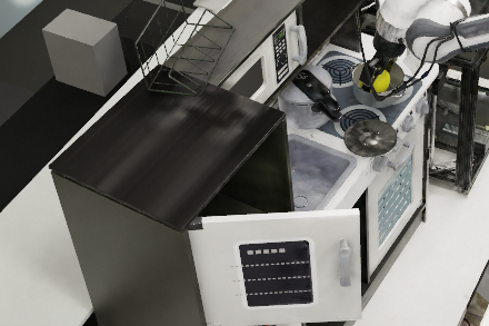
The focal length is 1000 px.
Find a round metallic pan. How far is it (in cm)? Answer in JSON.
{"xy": [356, 140], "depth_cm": 220.2}
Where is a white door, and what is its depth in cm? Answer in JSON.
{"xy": [241, 275], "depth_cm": 166.3}
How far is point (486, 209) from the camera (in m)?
2.719
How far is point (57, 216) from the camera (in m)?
2.151
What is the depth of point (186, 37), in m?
2.602
